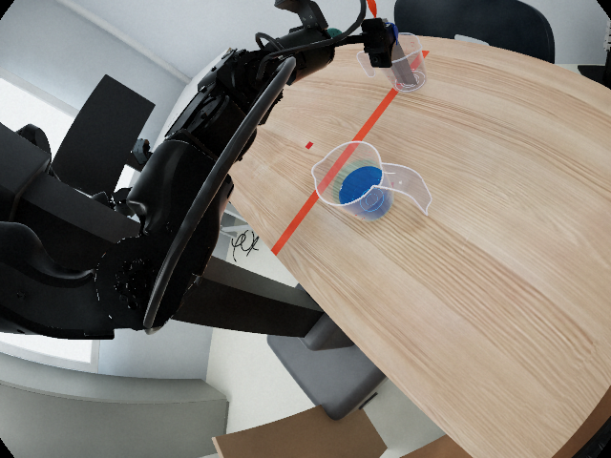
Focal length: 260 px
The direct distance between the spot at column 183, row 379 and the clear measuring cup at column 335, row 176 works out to 1668 millimetres.
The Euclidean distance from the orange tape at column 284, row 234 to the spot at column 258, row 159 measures 237 millimetres.
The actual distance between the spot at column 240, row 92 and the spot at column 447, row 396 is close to 391 millimetres.
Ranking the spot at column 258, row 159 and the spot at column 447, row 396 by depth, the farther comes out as the spot at column 258, row 159.
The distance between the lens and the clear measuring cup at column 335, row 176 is 358 millimetres.
